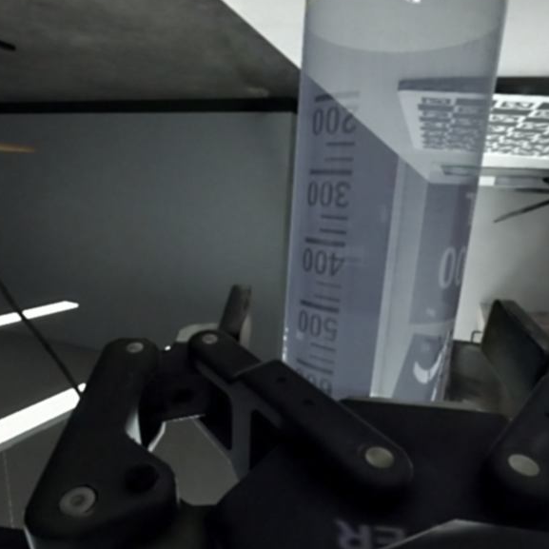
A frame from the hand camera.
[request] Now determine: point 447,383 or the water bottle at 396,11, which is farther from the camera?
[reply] point 447,383
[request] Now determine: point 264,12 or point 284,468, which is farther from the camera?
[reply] point 264,12
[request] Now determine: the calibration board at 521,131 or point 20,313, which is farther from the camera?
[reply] calibration board at 521,131
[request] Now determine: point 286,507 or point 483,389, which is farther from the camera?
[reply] point 483,389
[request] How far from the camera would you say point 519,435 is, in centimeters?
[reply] 8.3
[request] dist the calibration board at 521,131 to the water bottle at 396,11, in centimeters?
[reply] 40.0
